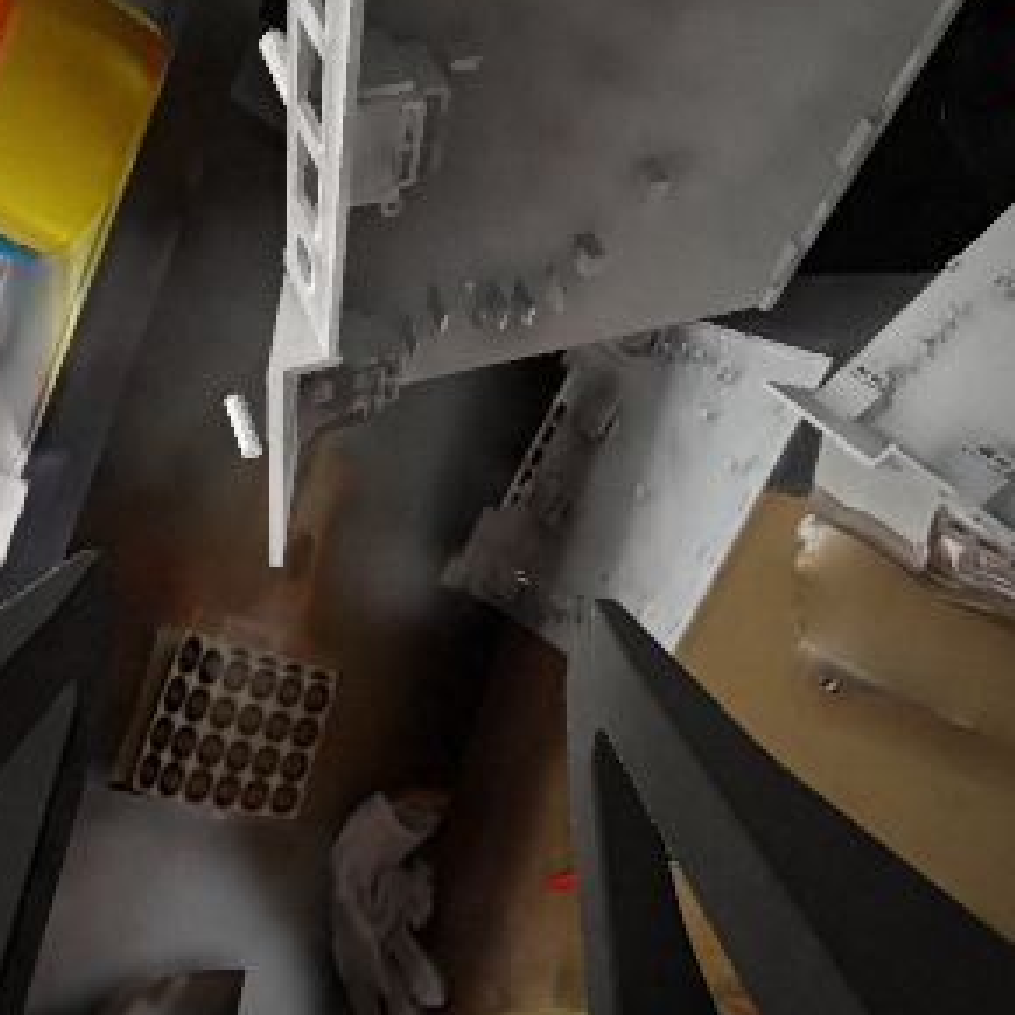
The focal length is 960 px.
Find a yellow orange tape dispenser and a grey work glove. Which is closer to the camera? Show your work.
Yellow orange tape dispenser: pixel (1, 141), depth ≈ 28.9 cm
Grey work glove: pixel (390, 953), depth ≈ 62.4 cm
Depths: 28.9 < 62.4
Answer: yellow orange tape dispenser
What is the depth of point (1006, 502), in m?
0.381
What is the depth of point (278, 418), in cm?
16.0
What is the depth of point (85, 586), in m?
0.101
